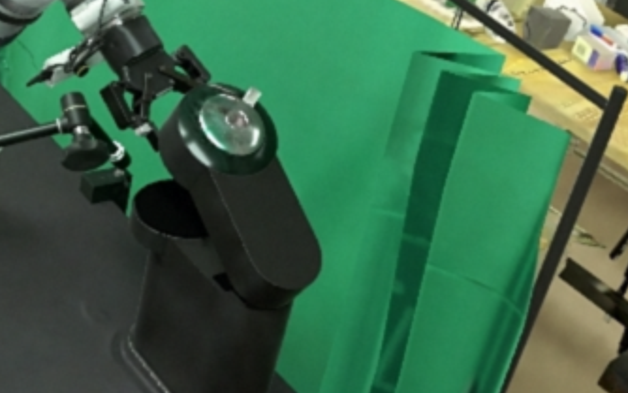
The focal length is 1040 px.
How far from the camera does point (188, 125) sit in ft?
4.250

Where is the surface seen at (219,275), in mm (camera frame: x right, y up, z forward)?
(-118, -98, 1342)

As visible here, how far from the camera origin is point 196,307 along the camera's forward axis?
1.372 metres

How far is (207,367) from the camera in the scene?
4.524ft

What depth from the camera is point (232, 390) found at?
137.8 cm

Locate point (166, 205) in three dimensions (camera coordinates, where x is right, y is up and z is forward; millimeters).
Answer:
(-198, -11, 1441)

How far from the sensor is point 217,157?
50.85 inches

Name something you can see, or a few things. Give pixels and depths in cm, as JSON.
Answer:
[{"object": "black coffee machine", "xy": [224, 220], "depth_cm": 128.2}, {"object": "black jointed arm stand", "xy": [93, 185], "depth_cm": 179.5}]

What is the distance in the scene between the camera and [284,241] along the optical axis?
1291mm

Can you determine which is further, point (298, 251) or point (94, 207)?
point (94, 207)

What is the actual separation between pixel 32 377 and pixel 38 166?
51.1 cm

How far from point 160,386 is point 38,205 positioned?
0.459 metres

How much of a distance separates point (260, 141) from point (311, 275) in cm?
18.1

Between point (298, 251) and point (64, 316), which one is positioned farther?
point (64, 316)

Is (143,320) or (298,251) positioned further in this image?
(143,320)

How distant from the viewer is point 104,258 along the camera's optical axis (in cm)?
170.1

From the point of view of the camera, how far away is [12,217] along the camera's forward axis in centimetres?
173.9

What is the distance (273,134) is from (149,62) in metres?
0.186
